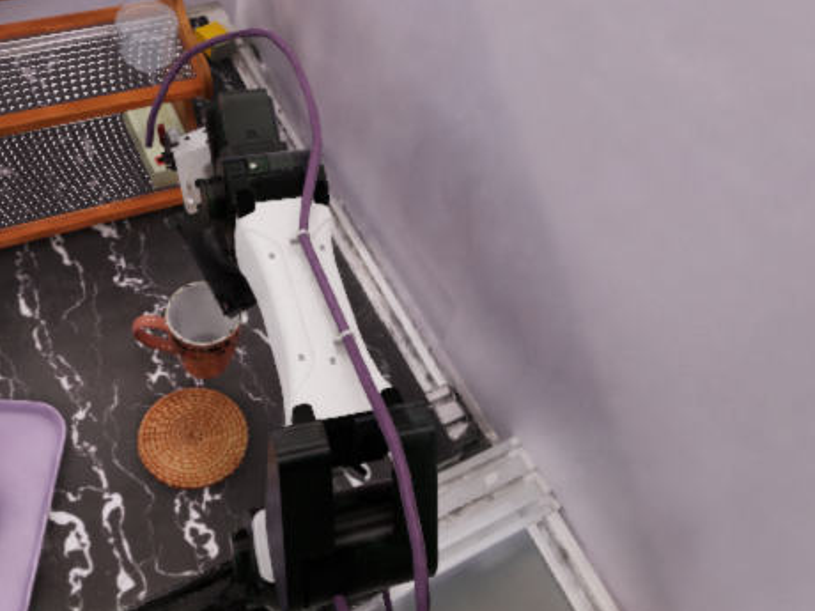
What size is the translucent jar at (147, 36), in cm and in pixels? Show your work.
Actual size ≈ 7.6 cm
Edge pixels: (147, 0), (147, 70)
Apparent size = 70 − 0 = 70 px
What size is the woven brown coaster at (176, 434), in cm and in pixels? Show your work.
Actual size ≈ 10.9 cm
Edge pixels: (136, 439), (248, 439)
Apparent size = 248 − 136 = 112 px
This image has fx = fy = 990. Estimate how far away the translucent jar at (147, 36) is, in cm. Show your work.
Distance from the camera = focal length × actual size / apparent size = 990 × 7.6 / 70 = 107.5 cm
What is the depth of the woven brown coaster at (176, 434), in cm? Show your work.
Distance from the camera = focal length × actual size / apparent size = 990 × 10.9 / 112 = 96.3 cm
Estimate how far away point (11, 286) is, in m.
1.058
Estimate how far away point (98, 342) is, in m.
1.040
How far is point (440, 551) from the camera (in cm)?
98.1
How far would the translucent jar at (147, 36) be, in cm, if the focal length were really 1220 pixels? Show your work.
Distance from the camera = focal length × actual size / apparent size = 1220 × 7.6 / 70 = 132.5 cm
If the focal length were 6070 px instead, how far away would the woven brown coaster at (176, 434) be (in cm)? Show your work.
Distance from the camera = focal length × actual size / apparent size = 6070 × 10.9 / 112 = 590.7 cm
